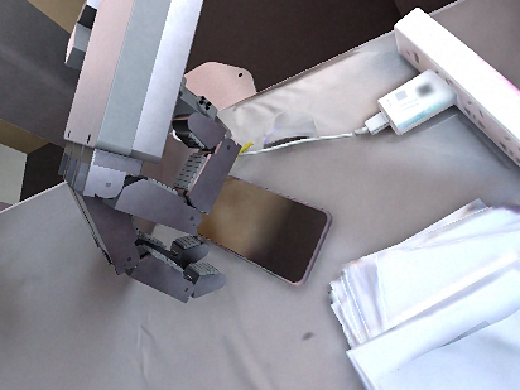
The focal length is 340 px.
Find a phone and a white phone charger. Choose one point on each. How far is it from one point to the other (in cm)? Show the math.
Phone: pixel (249, 231), depth ≈ 35.3 cm
White phone charger: pixel (394, 109), depth ≈ 31.6 cm
Gap across the image ≈ 18.4 cm
Depth gap = 35.3 - 31.6 = 3.7 cm
Total distance = sqrt(gap across the image^2 + depth gap^2) = sqrt(18.4^2 + 3.7^2) = 18.8 cm
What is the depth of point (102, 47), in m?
0.196
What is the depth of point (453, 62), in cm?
28.8
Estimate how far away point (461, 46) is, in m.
0.289
